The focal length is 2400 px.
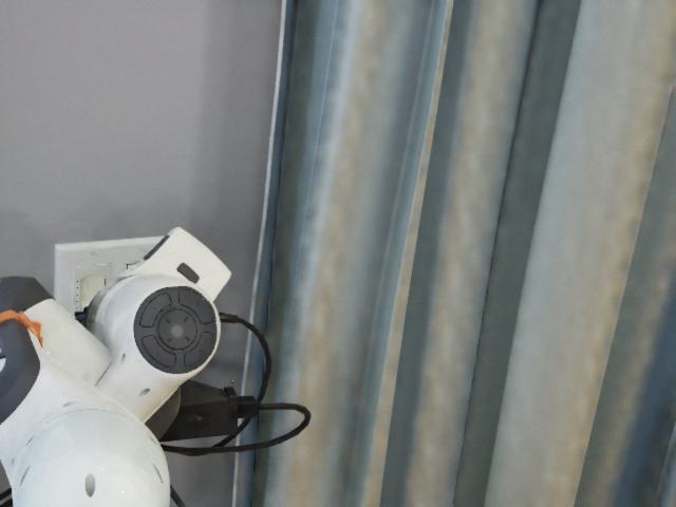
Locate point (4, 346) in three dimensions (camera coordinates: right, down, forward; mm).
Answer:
(-246, 69, 1774)

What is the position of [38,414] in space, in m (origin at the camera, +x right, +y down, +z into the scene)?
(-0.211, 0.114, 1.697)

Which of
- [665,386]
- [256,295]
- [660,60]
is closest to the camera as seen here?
[660,60]

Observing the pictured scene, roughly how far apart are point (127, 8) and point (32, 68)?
9.7cm

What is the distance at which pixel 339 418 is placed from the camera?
223.9 centimetres

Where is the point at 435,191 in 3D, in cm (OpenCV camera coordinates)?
(8.7, -5.5, 214.0)

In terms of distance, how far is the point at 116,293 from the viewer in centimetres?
195.0

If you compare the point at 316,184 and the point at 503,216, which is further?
the point at 503,216

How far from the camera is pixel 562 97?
2.08 m

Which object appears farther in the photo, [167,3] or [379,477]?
[379,477]

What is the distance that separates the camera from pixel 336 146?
2.01 metres

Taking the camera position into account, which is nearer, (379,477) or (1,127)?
(1,127)

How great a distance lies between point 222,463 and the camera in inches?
94.88

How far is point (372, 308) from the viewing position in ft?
7.12

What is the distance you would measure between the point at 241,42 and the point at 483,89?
0.707ft

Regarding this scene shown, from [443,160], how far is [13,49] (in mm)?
386

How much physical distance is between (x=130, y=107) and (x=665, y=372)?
650 millimetres

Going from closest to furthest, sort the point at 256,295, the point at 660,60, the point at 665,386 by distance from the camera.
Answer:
the point at 660,60 → the point at 256,295 → the point at 665,386

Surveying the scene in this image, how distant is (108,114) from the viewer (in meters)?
2.10

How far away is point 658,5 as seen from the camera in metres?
2.00

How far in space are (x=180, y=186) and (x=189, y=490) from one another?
1.279 feet

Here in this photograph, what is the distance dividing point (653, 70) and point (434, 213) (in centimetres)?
24.5

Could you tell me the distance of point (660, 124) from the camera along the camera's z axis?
2.09m
